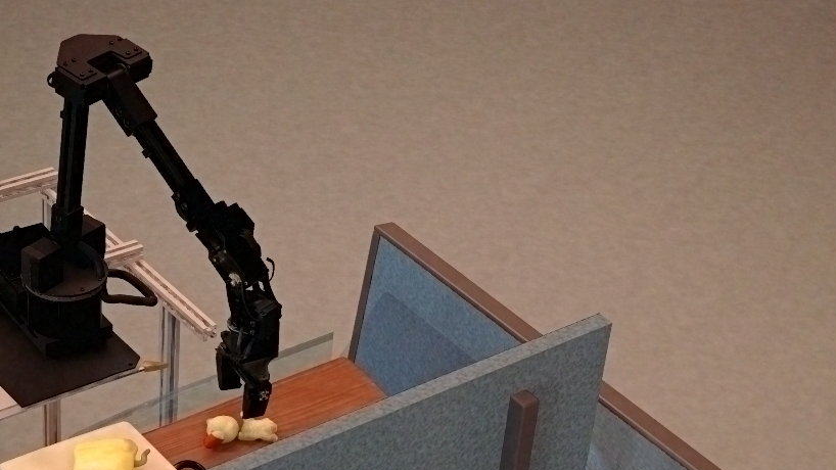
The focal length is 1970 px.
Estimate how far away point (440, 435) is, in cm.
189.4
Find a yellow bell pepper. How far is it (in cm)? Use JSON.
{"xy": [111, 467], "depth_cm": 196.2}
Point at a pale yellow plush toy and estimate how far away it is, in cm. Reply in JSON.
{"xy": [225, 428], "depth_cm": 221.6}
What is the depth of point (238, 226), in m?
2.09
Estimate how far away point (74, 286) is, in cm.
225.6
